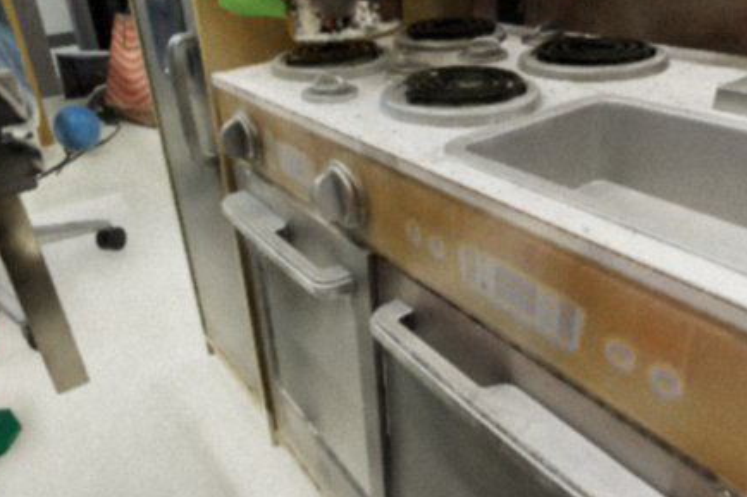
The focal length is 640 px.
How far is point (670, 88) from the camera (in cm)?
52.9
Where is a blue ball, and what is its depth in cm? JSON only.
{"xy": [85, 131], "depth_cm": 221.4}
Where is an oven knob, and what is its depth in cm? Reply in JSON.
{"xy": [326, 195], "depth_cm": 51.4}
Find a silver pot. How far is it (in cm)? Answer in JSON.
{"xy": [350, 14], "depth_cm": 60.1}
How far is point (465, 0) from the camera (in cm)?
86.6
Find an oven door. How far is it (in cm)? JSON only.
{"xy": [300, 334], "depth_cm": 76.2}
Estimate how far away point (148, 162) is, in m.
2.140
